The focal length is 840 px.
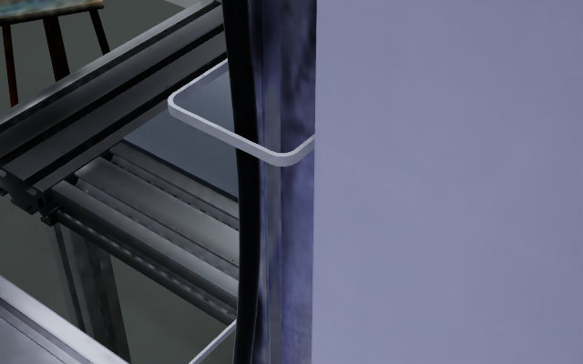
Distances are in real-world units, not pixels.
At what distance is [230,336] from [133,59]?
0.85 meters

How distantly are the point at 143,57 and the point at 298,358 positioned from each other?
0.34 metres

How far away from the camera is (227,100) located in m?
0.58

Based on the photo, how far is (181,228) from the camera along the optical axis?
48.8cm

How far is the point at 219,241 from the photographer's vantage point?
0.48 metres

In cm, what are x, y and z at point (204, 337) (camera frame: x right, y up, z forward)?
(-14.5, -25.9, 140.3)

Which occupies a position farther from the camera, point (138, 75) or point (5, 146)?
point (138, 75)

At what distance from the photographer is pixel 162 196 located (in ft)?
1.67

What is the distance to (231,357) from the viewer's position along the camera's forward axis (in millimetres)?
1371

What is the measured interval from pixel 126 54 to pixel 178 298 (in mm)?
885

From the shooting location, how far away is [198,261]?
0.47m

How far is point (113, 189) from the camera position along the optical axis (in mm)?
515

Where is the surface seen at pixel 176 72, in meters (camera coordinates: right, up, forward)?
(-0.085, 0.081, 0.617)

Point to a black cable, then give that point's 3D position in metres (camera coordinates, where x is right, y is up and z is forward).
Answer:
(246,345), at (-0.018, -0.067, 0.343)

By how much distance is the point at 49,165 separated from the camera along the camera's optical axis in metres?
0.54

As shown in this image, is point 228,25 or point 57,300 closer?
point 228,25

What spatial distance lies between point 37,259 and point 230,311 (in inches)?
45.69

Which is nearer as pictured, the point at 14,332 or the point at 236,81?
the point at 236,81
